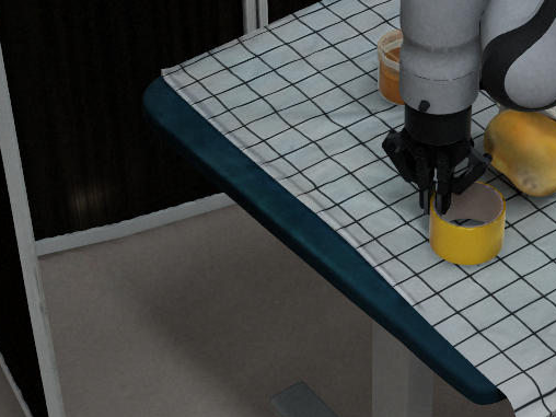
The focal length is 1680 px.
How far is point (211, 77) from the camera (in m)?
2.201
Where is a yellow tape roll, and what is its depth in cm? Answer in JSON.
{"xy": [484, 210], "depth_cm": 198.5}
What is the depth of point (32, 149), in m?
2.808
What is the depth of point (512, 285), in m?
1.923
